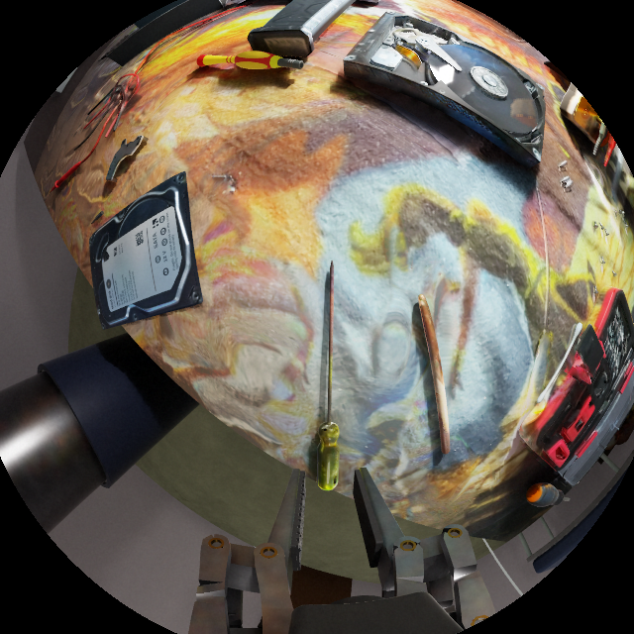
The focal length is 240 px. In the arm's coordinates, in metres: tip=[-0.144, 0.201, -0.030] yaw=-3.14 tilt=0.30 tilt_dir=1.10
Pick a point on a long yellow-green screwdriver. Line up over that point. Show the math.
Long yellow-green screwdriver: pixel (329, 435)
Spot straight below the gripper: (333, 459)
Gap right in the picture ≈ -0.003 m
Gap up in the picture ≈ 0.022 m
Picture right, in the arm's axes = (cos(yaw), sin(yaw)) = (cos(-3.14), sin(-3.14)) = (-1.000, -0.002)
Picture up, in the arm's axes = (-sin(yaw), cos(yaw)) = (0.002, -1.000)
Move = gap right * picture right + gap up * picture up = -0.003 * (-1.000, -0.002) + 0.022 * (0.002, -1.000) = (0.003, -0.022) m
Goal = tip + move = (-0.144, 0.201) + (0.003, -0.022) = (-0.141, 0.179) m
Distance to move = sqrt(0.003^2 + (-0.022)^2) = 0.022 m
Lined up to begin with (within 0.02 m)? 0.022 >= 0.02, so no
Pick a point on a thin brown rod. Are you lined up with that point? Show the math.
Thin brown rod: pixel (439, 391)
Spot straight below the gripper: (333, 459)
Gap right in the picture ≈ 0.066 m
Gap up in the picture ≈ 0.052 m
Picture right, in the arm's axes = (cos(yaw), sin(yaw)) = (cos(-3.14), sin(-3.14)) = (-1.000, -0.002)
Picture up, in the arm's axes = (-sin(yaw), cos(yaw)) = (0.002, -1.000)
Move = gap right * picture right + gap up * picture up = 0.066 * (-1.000, -0.002) + 0.052 * (0.002, -1.000) = (-0.066, -0.052) m
Goal = tip + move = (-0.144, 0.201) + (-0.066, -0.052) = (-0.210, 0.149) m
Distance to move = sqrt((-0.066)^2 + (-0.052)^2) = 0.084 m
Lined up (within 0.02 m)? 0.084 >= 0.02, so no
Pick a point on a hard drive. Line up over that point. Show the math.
Hard drive: pixel (159, 255)
Spot straight below the gripper: (333, 459)
Gap right in the picture ≈ -0.129 m
Gap up in the picture ≈ 0.141 m
Picture right, in the arm's axes = (cos(yaw), sin(yaw)) = (cos(-3.14), sin(-3.14)) = (-1.000, -0.002)
Picture up, in the arm's axes = (-sin(yaw), cos(yaw)) = (0.002, -1.000)
Move = gap right * picture right + gap up * picture up = -0.129 * (-1.000, -0.002) + 0.141 * (0.002, -1.000) = (0.129, -0.141) m
Goal = tip + move = (-0.144, 0.201) + (0.129, -0.141) = (-0.015, 0.060) m
Distance to move = sqrt(0.129^2 + (-0.141)^2) = 0.191 m
Lined up to begin with (within 0.02 m)? 0.191 >= 0.02, so no
